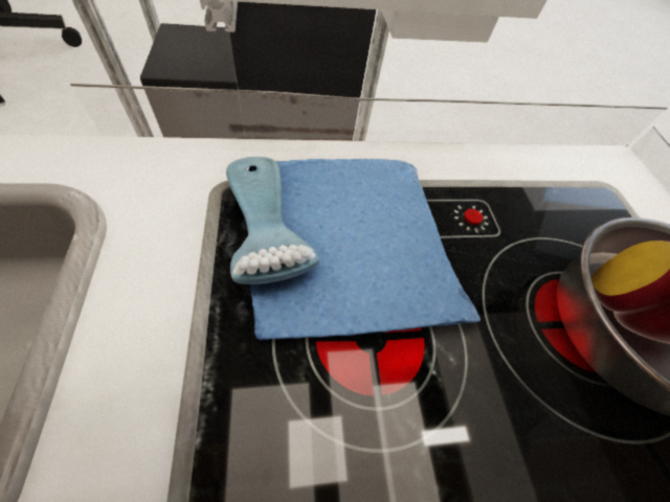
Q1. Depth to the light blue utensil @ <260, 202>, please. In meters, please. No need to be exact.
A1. Approx. 0.18 meters.

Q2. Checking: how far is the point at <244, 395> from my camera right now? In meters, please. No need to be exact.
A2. Approx. 0.13 meters.

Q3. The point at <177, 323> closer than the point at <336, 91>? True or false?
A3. True.

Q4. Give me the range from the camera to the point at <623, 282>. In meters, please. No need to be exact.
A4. Approx. 0.15 meters.

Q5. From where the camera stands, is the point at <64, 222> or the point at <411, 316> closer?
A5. The point at <411, 316>.

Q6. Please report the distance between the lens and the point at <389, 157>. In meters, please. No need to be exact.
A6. Approx. 0.23 meters.

